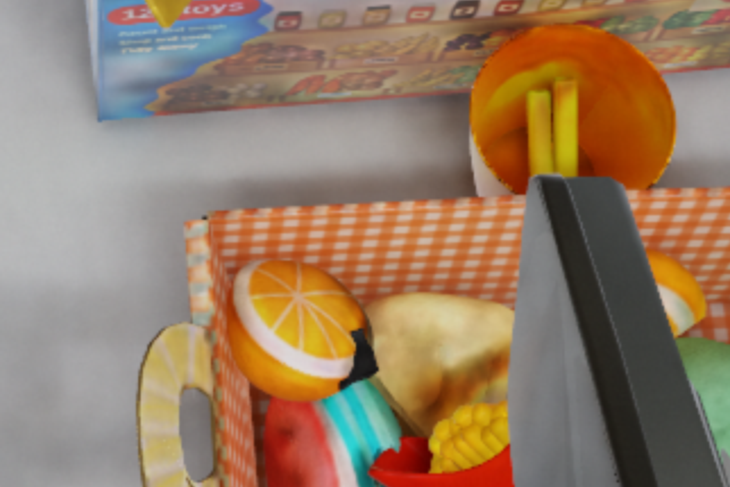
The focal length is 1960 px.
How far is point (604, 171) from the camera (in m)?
0.82
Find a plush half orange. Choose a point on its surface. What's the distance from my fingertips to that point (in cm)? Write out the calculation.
Where the fingertips would meet: pixel (96, 238), depth ≈ 14.9 cm
Plush half orange: pixel (309, 315), depth ≈ 72.9 cm
Ahead = object depth − fingertip depth = 72.9 − 14.9 = 58.0 cm
Right of the fingertips ≈ 7.1 cm
Down from the fingertips ≈ 5.5 cm
Straight-line distance = √(ahead² + right² + down²) = √(58.0² + 7.1² + 5.5²) = 58.7 cm
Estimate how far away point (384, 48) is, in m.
0.79
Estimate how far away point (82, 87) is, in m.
0.85
